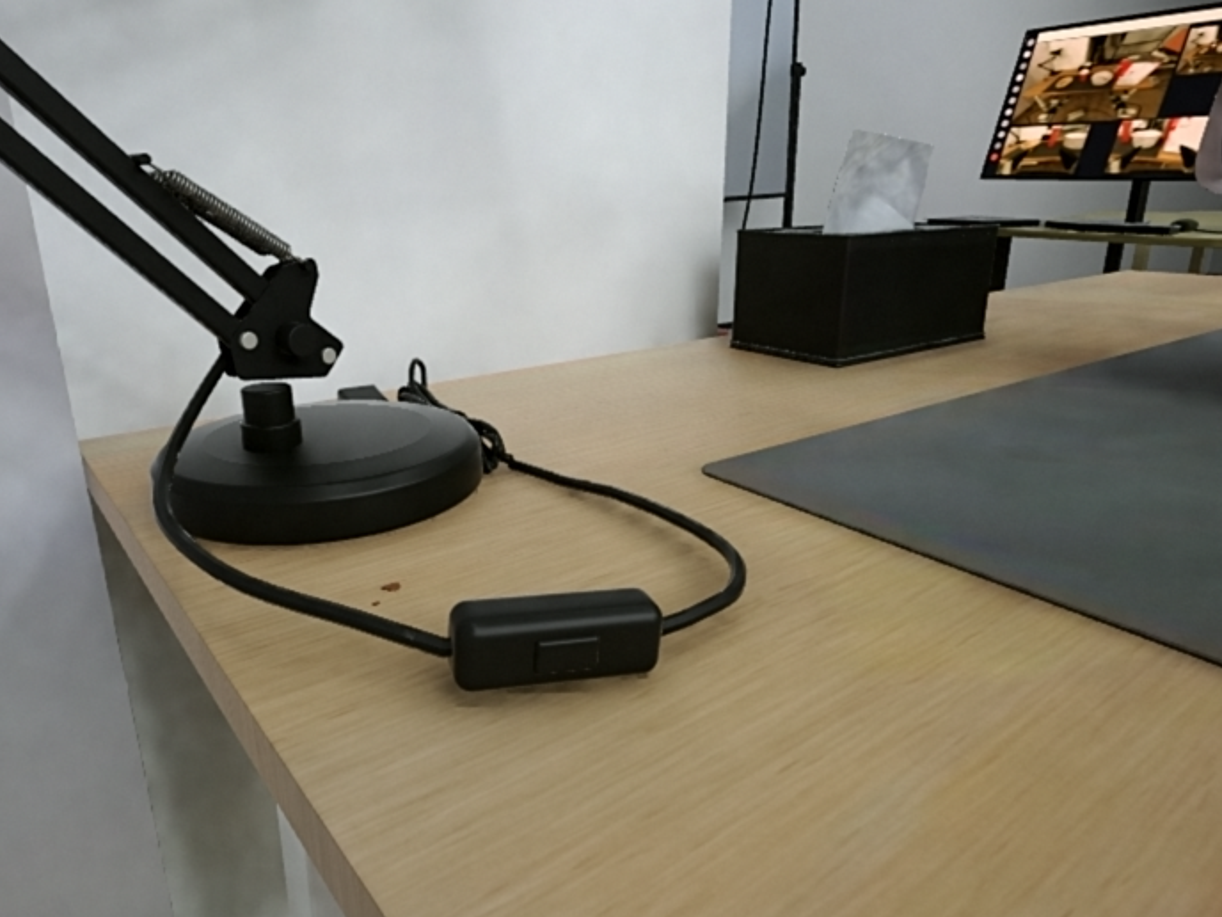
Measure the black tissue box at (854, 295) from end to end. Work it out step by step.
Actual size ≈ 22.1 cm
Endpoints: (733, 299), (989, 291)
Size in the image = √((989 - 733)² + (299 - 291)²) = 256 px
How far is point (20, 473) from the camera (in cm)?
41.2
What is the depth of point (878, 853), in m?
0.170
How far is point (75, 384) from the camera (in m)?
0.465
